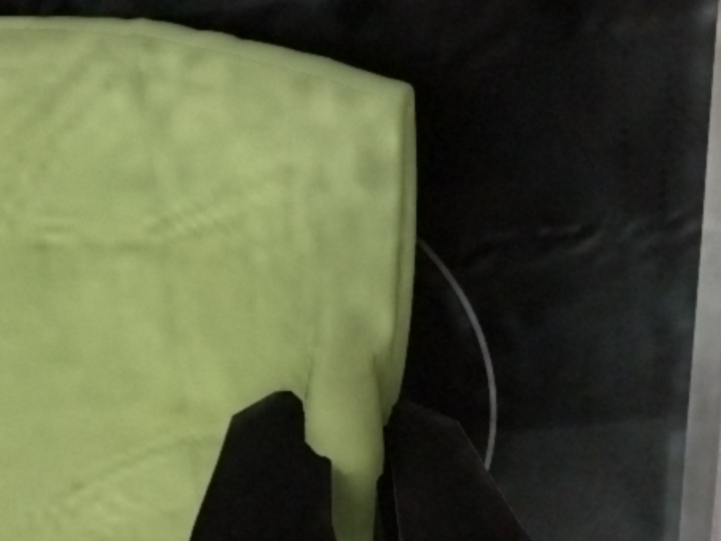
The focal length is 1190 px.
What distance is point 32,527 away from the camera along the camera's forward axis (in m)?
0.190

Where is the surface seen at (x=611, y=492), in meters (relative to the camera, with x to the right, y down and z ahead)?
(0.043, 0.038, 0.208)

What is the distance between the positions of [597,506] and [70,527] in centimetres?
9.0

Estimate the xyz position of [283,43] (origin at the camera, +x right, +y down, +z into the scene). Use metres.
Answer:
(-0.011, -0.031, 0.165)

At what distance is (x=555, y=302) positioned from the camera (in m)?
0.189

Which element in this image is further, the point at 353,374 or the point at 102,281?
the point at 102,281

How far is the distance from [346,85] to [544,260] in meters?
0.054

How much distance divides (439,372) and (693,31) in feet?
0.210

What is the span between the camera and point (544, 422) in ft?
0.654

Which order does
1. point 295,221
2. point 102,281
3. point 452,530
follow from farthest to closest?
point 102,281 > point 295,221 > point 452,530

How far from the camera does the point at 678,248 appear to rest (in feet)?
0.612

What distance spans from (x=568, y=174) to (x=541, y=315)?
0.024 metres

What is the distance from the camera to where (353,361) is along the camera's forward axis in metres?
0.146

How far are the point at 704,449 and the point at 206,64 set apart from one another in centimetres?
10.9

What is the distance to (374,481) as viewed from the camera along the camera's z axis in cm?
14.2

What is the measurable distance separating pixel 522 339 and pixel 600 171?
0.098 feet

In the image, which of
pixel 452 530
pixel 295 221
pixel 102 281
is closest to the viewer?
pixel 452 530

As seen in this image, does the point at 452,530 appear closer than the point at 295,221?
Yes

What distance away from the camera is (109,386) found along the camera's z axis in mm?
179

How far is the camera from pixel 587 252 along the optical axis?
0.608 feet

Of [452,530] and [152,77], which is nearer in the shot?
[452,530]

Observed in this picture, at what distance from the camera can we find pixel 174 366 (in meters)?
0.176

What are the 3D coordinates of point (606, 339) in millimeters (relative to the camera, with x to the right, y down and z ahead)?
(39, 11, 193)
